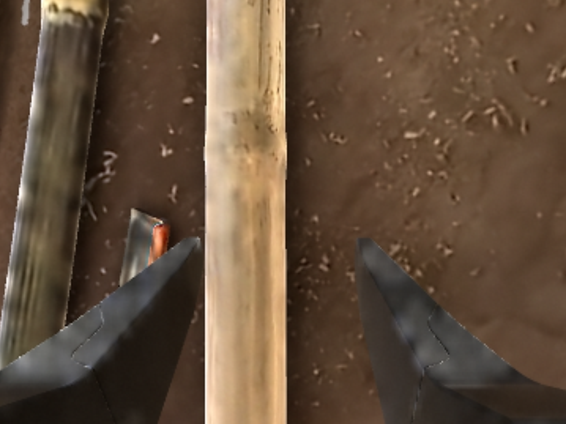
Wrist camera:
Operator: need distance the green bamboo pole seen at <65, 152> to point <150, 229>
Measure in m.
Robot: 0.05 meters
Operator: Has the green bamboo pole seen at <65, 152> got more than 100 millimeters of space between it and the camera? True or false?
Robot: True
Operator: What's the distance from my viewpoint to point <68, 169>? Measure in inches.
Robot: 7 inches
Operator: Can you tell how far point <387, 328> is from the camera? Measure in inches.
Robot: 3 inches
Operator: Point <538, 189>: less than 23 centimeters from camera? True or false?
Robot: True
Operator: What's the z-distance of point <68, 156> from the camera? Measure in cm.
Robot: 19 centimeters
